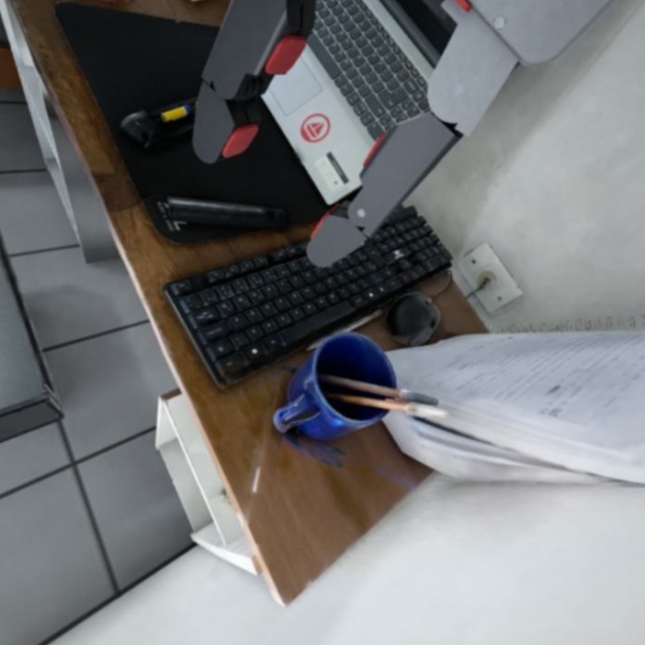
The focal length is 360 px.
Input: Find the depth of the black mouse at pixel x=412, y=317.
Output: 48.1 centimetres
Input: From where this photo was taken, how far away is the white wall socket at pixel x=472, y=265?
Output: 65.5 centimetres
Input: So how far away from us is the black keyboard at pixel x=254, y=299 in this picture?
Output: 39.5 centimetres
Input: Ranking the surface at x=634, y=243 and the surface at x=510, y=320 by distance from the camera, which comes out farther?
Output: the surface at x=510, y=320
